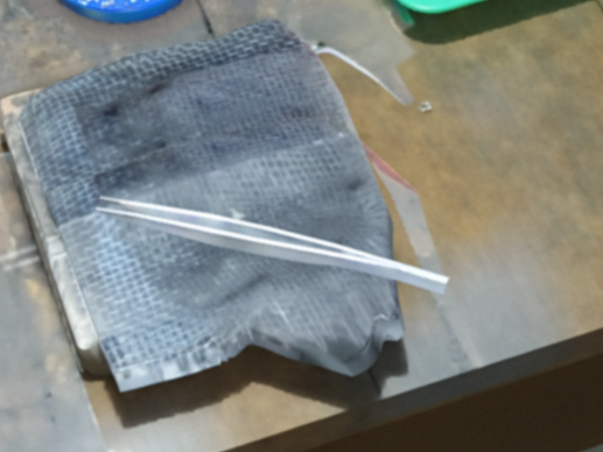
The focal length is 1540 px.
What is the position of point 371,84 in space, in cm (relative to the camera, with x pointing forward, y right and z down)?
(76.4, 3.4, -6.9)

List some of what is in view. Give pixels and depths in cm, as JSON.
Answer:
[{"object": "silver tweezers", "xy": [298, 252], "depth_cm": 64.4}, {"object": "dark grey sheet", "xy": [226, 134], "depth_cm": 68.8}]

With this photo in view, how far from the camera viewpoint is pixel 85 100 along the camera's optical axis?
27.59 inches

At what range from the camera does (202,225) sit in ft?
2.159

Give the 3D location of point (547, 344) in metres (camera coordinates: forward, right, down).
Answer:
(0.676, 0.108, 0.052)

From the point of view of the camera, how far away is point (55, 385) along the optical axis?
661mm

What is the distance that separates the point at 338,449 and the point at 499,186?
156mm

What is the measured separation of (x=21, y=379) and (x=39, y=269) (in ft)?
0.189

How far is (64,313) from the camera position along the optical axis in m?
0.663

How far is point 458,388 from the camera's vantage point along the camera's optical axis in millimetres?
677

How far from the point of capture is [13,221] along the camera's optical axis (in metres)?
0.712

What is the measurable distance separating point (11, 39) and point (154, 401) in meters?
0.224

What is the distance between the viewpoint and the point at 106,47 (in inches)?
30.58

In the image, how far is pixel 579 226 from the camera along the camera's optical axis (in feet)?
2.343
